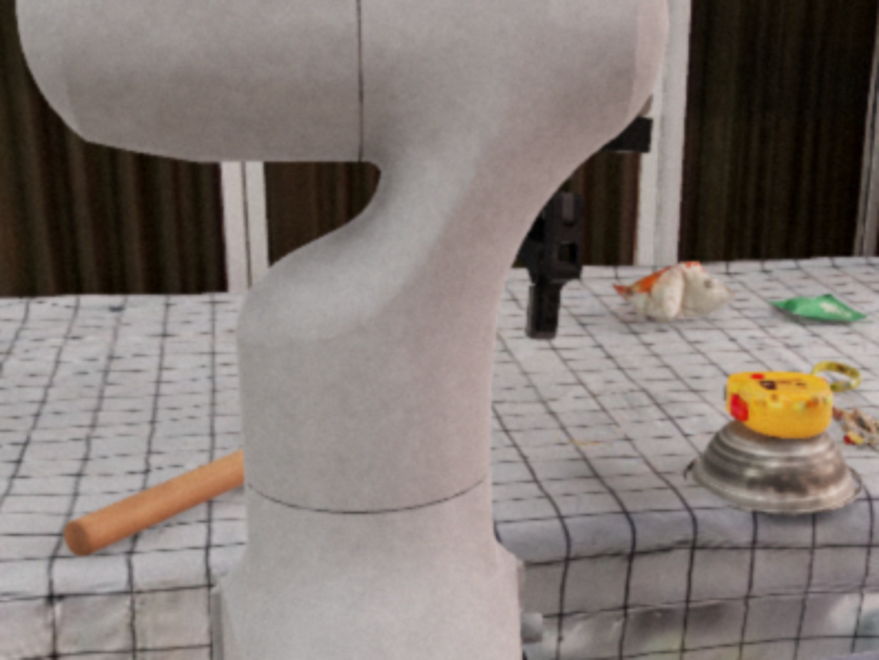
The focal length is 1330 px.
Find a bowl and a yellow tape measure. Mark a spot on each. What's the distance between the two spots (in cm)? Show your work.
Bowl: at (738, 450), depth ~ 96.6 cm
Yellow tape measure: at (789, 401), depth ~ 94.9 cm
Difference in the image plane ~ 4.9 cm
Depth difference = 96.6 - 94.9 = 1.7 cm
Total distance = sqrt(difference in the image plane**2 + depth difference**2) = sqrt(4.9**2 + 1.7**2) = 5.2 cm
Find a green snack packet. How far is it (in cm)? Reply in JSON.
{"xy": [798, 304], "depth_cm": 145.9}
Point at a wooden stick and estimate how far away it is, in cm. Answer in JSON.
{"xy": [129, 521], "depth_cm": 87.0}
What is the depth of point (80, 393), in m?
1.172
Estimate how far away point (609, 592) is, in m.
0.929
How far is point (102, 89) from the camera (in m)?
0.491
